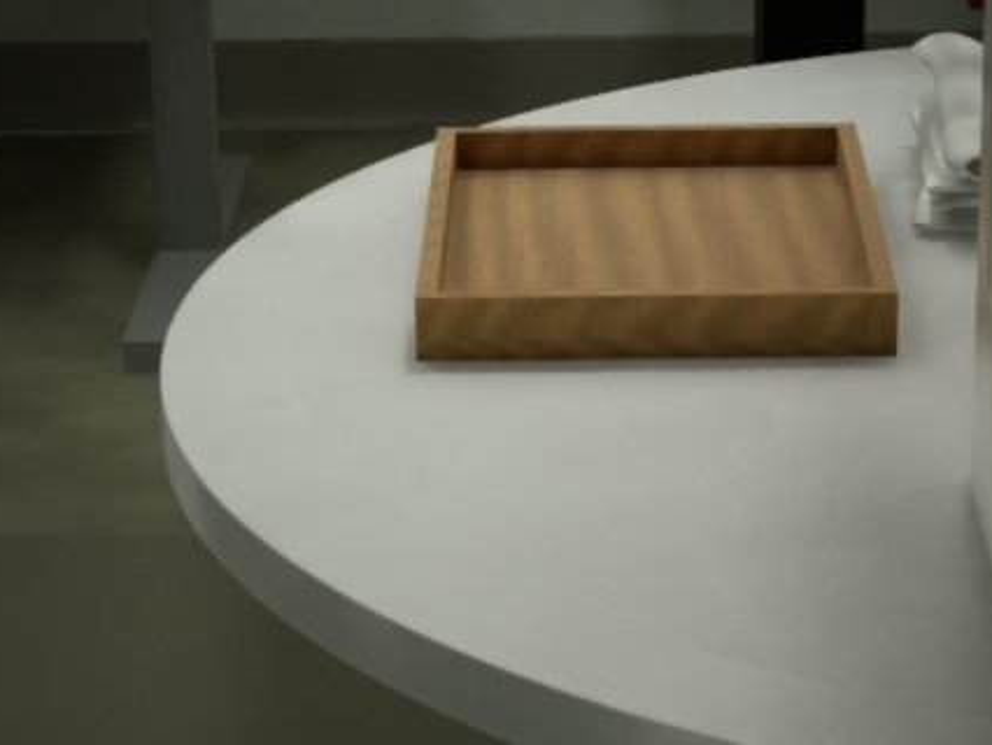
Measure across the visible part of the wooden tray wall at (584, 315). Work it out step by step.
Physical size ≈ 17.2 cm
Edge pixels: (414, 315), (874, 315)
Size in pixels = 874 − 414 = 460 px
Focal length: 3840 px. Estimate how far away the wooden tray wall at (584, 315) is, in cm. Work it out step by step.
Distance = focal length × physical size ÷ size in pixels = 3840 × 17.2 ÷ 460 = 143.6 cm
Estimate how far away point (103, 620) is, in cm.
313.3
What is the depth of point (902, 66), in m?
1.842
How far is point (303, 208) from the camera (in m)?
1.633
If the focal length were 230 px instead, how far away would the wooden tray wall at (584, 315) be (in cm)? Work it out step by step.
Distance = focal length × physical size ÷ size in pixels = 230 × 17.2 ÷ 460 = 8.6 cm
